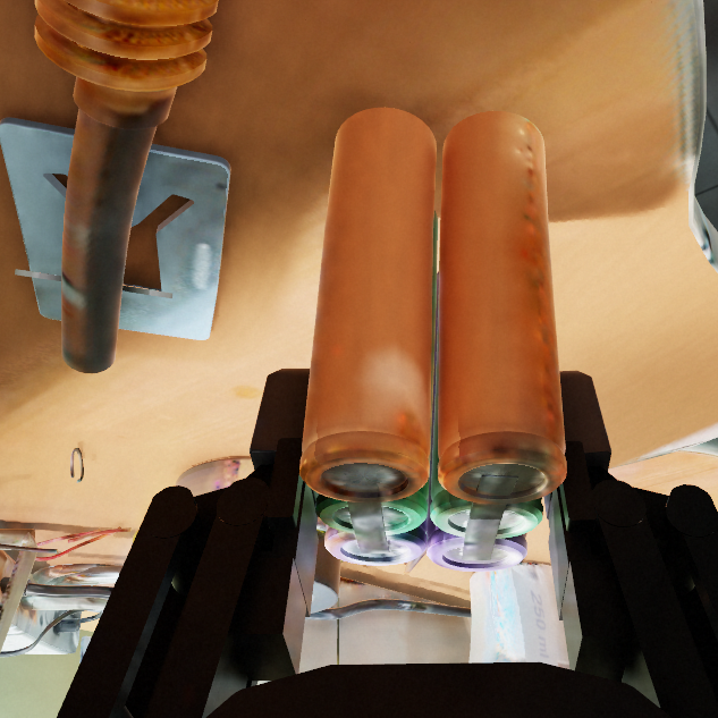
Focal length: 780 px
TCP lateral offset to the orange soldering iron at x=120, y=67 ... Left by 4.9 cm.
gripper advance to level with the orange soldering iron at x=120, y=67 ... 2.7 cm.
the flat metal plate at x=178, y=242 offset left or right of the jaws ... Left by 6.1 cm.
forward reach from the gripper tips to the flat metal plate at x=178, y=242 ... 6.5 cm.
